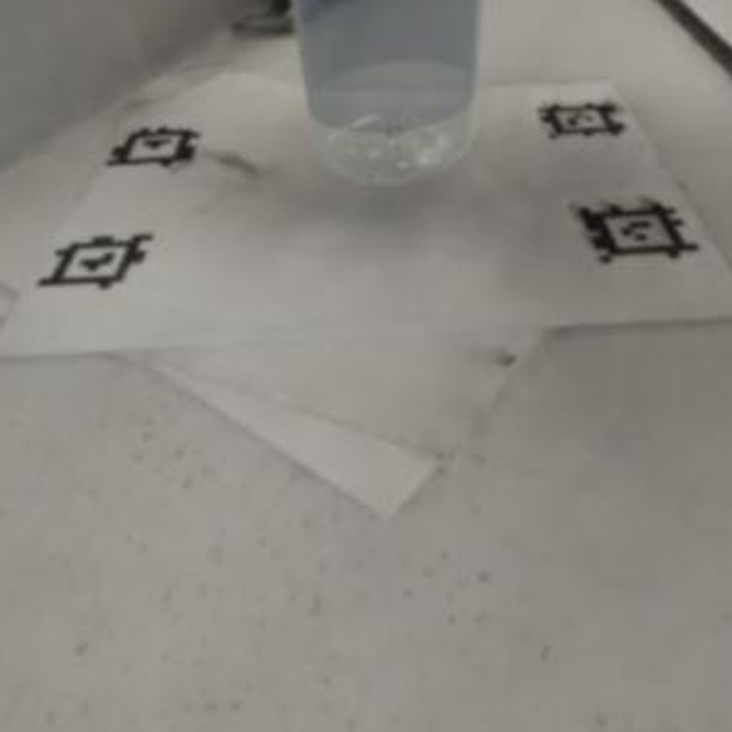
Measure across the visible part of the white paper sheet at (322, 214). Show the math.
Actual span ≈ 27.7 cm
Edge pixels: (59, 228), (682, 195)
Span in the image = √((682 − 59)² + (228 − 195)²) = 624 px
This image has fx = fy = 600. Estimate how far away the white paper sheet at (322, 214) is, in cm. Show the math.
Distance = focal length × actual span ÷ span in the image = 600 × 27.7 ÷ 624 = 26.6 cm
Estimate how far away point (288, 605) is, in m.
0.154
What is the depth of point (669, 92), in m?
0.334
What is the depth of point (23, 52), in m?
0.314
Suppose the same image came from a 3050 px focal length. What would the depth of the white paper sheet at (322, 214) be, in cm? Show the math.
Distance = focal length × actual span ÷ span in the image = 3050 × 27.7 ÷ 624 = 135.4 cm
